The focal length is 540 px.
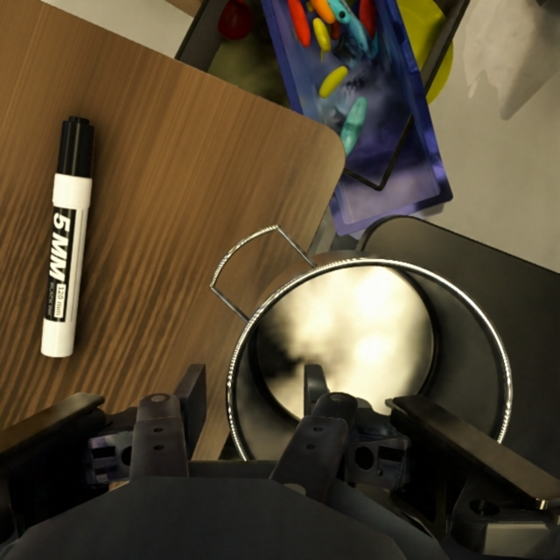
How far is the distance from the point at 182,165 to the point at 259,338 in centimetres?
9.4

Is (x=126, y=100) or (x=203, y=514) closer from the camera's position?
(x=203, y=514)

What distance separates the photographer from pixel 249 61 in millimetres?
808

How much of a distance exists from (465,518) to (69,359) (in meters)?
0.228

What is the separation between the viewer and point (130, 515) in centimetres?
6.3

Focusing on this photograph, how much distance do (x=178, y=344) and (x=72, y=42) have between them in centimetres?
15.6

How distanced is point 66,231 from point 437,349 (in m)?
0.182

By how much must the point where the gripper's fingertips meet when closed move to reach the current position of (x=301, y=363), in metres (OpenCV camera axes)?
(0.019, -0.004, 0.043)

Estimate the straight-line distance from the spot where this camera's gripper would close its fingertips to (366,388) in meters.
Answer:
0.067

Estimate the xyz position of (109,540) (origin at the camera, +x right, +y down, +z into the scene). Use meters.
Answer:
(-0.019, 0.029, 0.059)

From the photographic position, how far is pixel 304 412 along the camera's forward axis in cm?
19.7

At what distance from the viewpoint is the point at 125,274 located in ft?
0.899

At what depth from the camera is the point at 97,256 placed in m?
0.273

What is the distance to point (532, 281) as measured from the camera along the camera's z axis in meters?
0.244

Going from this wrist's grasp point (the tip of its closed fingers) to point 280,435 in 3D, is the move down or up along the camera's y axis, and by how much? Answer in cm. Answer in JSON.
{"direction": "down", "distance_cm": 2.4}

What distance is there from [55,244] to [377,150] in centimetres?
52.4

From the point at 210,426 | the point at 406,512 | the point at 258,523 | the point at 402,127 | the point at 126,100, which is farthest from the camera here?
the point at 402,127

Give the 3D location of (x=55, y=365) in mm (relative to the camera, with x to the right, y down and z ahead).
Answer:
(-118, 45, 281)

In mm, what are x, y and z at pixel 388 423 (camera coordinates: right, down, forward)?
(31, 40, 152)

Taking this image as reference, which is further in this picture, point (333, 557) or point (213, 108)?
point (213, 108)

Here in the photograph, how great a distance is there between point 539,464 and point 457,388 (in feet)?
0.250

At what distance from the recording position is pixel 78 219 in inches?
10.10

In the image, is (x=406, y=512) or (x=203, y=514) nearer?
(x=203, y=514)

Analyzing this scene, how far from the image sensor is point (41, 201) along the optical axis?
0.881ft

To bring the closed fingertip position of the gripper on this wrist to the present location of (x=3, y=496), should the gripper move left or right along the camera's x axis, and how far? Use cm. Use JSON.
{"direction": "left", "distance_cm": 4.9}

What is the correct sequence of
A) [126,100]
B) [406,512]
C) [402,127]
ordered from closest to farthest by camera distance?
[406,512]
[126,100]
[402,127]

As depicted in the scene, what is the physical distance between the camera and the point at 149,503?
65 mm
